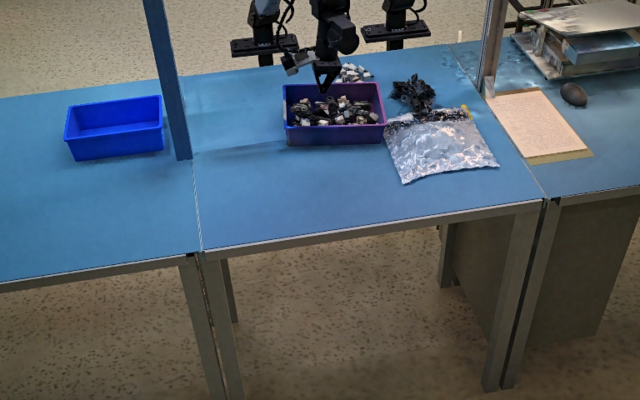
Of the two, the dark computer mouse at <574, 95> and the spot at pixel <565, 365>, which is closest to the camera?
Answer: The dark computer mouse at <574, 95> is the nearer one.
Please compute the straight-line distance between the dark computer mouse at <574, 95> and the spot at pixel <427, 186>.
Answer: That's roughly 0.54 m.
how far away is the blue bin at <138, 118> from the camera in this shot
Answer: About 1.82 m.
